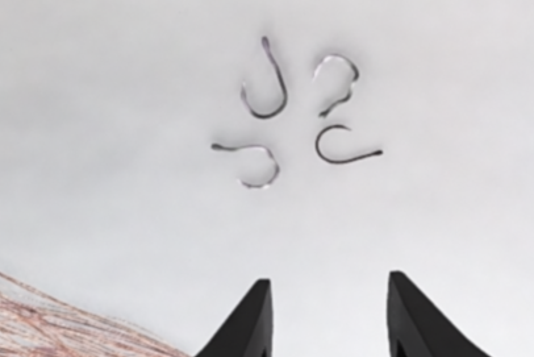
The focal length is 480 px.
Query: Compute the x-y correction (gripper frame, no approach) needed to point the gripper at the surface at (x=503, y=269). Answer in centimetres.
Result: It's 9 cm right and 8 cm down in the gripper's frame.
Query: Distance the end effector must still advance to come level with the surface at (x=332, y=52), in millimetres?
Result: It's 102 mm.
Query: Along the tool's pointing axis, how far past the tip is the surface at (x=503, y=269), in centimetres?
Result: 10 cm forward.
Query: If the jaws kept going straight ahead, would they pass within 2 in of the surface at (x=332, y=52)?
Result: Yes.
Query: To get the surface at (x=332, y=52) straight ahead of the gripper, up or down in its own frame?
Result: To aim directly at the surface at (x=332, y=52), the end effector must shift, in its own frame, up.
